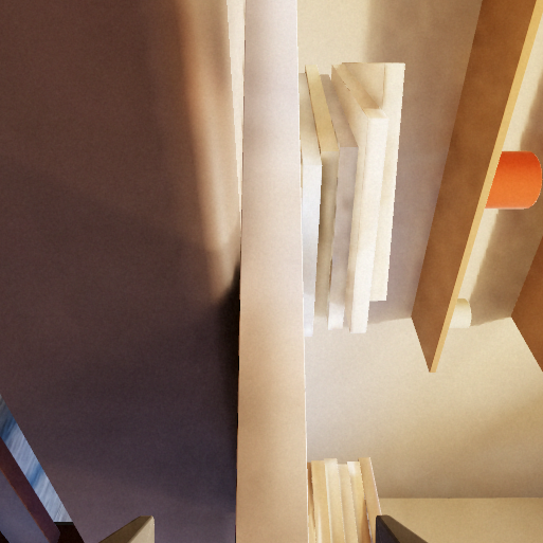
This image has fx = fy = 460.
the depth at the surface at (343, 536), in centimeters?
About 63.5 centimeters.
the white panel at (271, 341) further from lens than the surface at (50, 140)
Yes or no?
Yes.
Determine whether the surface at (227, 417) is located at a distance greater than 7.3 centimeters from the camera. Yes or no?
Yes.
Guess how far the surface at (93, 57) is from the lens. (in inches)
About 3.6 inches.
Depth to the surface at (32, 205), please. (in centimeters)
About 11.4 centimeters.
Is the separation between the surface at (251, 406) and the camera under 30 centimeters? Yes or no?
Yes.
